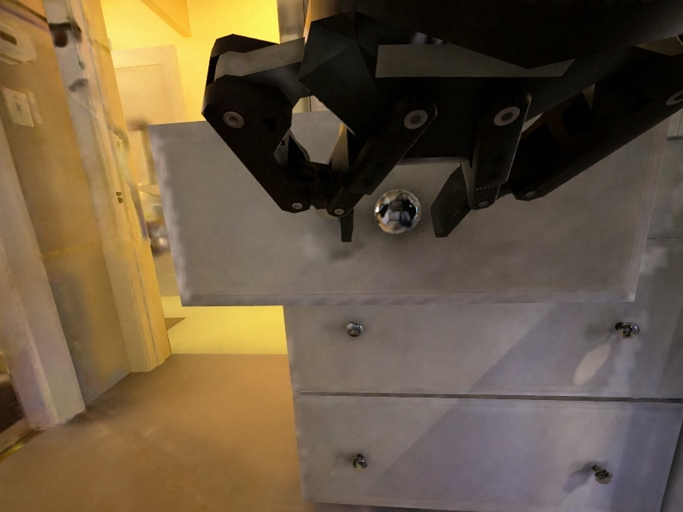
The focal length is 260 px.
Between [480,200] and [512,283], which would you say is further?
[512,283]

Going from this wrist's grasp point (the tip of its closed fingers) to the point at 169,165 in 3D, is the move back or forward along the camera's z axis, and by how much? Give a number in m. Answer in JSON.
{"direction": "forward", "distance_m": 0.037}

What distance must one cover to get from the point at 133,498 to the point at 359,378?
2.589 feet

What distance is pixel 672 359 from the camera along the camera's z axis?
0.475m

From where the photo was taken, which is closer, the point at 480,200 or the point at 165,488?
the point at 480,200

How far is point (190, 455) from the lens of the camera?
86.8 cm

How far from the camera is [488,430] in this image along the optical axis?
537 mm

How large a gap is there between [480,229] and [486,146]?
0.432 ft

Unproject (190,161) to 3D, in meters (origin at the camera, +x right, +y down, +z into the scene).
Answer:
(-0.117, -0.074, 0.207)

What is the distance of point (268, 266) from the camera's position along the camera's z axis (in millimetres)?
220

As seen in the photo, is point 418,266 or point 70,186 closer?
point 418,266

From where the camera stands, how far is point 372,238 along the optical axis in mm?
207

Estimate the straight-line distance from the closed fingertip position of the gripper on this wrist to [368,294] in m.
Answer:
0.069

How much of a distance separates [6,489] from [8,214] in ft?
2.771

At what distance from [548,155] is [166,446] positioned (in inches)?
49.55

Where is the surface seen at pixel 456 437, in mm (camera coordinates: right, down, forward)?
(239, 375, 547)

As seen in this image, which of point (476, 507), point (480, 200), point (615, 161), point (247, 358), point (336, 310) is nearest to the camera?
point (480, 200)

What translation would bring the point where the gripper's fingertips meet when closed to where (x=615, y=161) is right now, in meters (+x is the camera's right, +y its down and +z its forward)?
(0.156, -0.046, 0.009)

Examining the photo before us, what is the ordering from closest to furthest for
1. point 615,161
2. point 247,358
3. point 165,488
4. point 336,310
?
point 615,161 < point 336,310 < point 165,488 < point 247,358

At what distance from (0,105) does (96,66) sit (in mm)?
365

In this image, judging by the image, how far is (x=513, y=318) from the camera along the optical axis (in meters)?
0.485

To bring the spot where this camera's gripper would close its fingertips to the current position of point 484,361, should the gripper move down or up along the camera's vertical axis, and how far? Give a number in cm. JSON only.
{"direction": "down", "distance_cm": 22.1}

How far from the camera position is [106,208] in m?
1.156

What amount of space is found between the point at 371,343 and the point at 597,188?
418 mm

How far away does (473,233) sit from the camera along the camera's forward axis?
0.653ft

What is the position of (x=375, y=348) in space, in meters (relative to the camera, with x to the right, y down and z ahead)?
(0.067, 0.182, 0.521)

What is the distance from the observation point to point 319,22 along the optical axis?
0.194 ft
